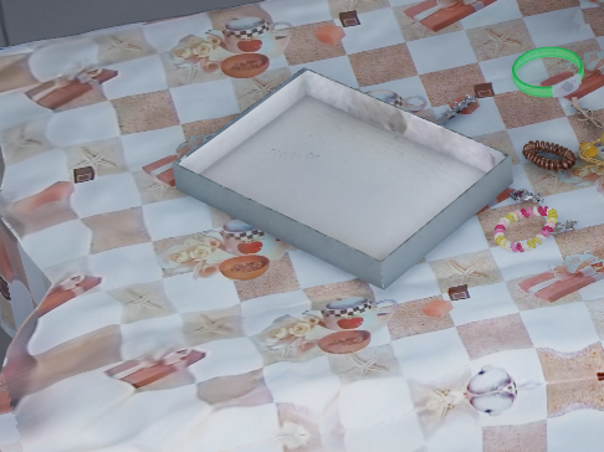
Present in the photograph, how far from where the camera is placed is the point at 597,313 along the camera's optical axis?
14.019 ft

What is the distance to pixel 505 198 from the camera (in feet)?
14.62

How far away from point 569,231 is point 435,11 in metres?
0.44

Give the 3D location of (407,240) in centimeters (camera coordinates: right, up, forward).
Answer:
(11.0, -1.5, 435.4)

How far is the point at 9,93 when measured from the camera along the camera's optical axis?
15.412 ft

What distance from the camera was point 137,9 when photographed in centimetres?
571.2

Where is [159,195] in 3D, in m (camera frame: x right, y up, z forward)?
(-0.154, 0.033, 4.520)

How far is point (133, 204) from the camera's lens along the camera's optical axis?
4512 millimetres

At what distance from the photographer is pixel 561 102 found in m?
4.58

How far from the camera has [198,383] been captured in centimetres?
424.9

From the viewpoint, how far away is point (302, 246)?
4.41 meters
